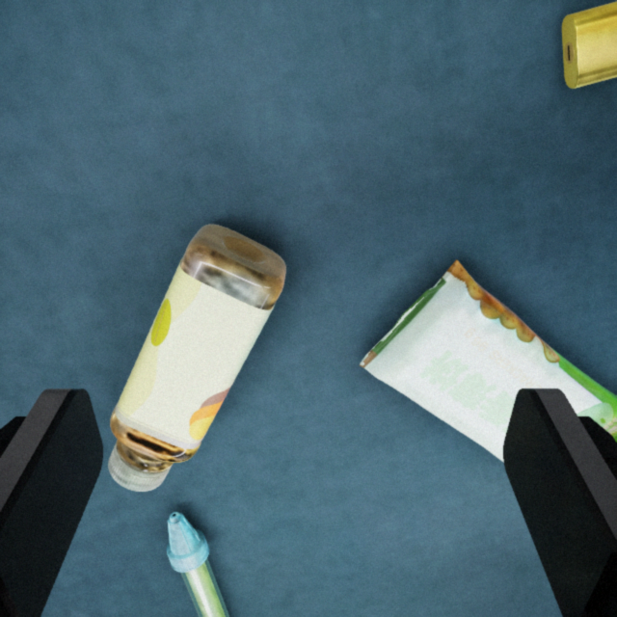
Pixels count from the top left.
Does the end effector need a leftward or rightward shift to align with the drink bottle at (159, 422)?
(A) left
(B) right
A
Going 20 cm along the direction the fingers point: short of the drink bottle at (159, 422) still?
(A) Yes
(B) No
B
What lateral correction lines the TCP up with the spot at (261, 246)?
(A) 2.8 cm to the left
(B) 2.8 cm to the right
A
